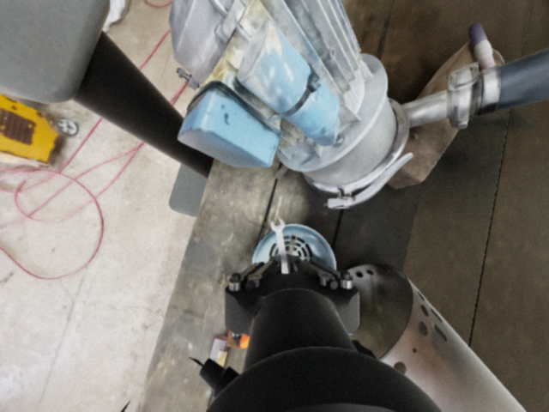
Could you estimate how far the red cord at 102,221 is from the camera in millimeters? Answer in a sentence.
The red cord at 102,221 appears at a camera distance of 1235mm.
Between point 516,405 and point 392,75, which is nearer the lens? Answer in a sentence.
In the comparison between point 392,75 and point 516,405, the closer to the camera is point 516,405.
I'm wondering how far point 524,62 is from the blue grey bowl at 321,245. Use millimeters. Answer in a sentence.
Taking depth into account, the blue grey bowl at 321,245 and point 524,62 are 320mm apart.
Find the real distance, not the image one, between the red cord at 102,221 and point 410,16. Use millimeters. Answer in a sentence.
The direct distance between the red cord at 102,221 and point 410,16 works out to 1936mm.
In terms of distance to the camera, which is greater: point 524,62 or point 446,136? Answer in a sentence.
Of point 524,62 and point 446,136, the more distant from the viewpoint is point 446,136.
